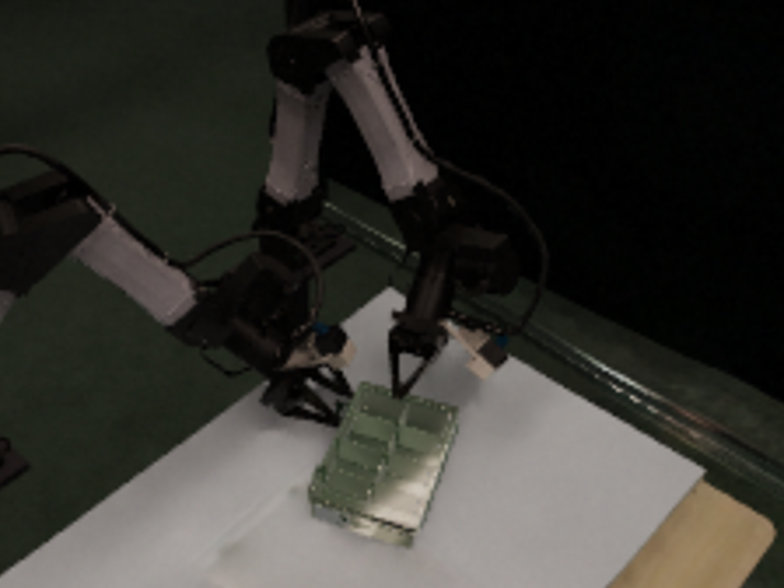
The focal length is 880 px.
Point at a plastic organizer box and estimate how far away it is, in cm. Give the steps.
Location: (386, 463)
Edge pixels: (329, 446), (440, 480)
Span in pixels = sqrt((440 - 329)^2 + (480 - 446)^2) = 116 px
Actual span ≈ 13.7 cm
Distance = focal length * actual span / span in pixels = 880 * 13.7 / 116 = 103.9 cm
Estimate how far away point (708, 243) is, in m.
1.795
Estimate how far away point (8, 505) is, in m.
1.853
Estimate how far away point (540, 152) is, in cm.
197.9
